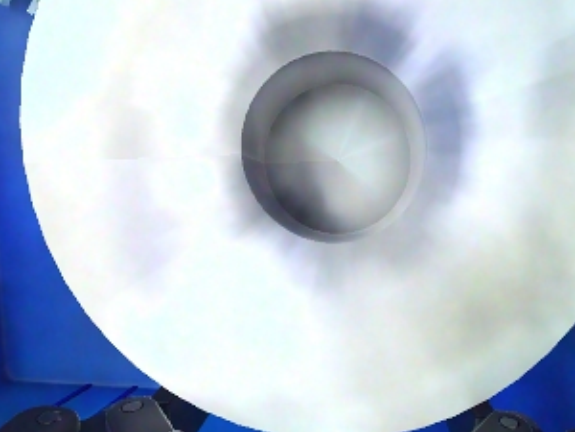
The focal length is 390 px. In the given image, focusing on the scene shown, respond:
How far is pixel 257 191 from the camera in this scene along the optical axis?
4.56 inches

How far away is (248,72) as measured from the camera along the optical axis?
111 mm

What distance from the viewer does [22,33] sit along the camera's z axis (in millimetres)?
277

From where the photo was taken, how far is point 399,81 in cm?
10.4

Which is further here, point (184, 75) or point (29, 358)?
point (29, 358)

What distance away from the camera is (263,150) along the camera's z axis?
0.423 feet

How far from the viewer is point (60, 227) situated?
4.71 inches

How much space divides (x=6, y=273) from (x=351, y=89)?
26.2cm

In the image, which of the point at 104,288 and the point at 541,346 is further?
the point at 104,288

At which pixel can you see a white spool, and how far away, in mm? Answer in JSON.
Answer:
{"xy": [345, 91], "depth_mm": 126}

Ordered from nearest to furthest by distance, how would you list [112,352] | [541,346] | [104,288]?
1. [541,346]
2. [104,288]
3. [112,352]

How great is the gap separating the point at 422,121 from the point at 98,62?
84 millimetres

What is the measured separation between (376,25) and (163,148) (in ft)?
0.208

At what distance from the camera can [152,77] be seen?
0.115 m

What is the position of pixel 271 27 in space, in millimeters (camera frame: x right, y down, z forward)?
(-2, -46, 109)

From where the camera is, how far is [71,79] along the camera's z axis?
0.119 metres

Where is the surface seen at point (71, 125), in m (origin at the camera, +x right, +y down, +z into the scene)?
(-0.054, -0.022, 0.119)
